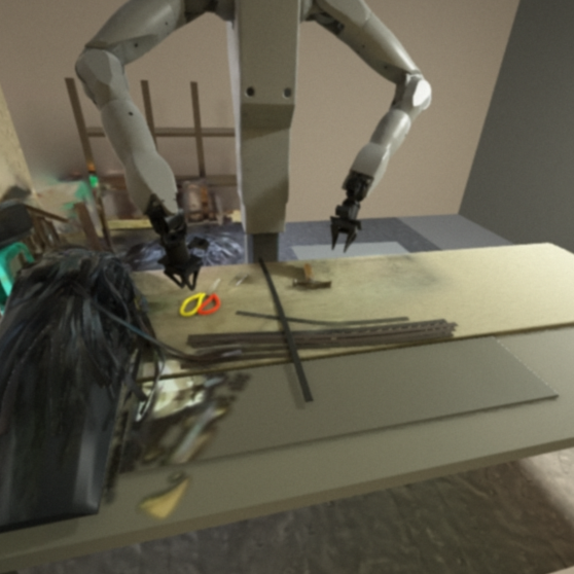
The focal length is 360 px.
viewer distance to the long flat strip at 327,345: 90.0 cm
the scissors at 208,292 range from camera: 109.6 cm
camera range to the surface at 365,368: 85.2 cm
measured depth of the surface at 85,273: 96.7 cm
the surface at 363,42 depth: 123.0 cm
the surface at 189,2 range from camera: 110.8 cm
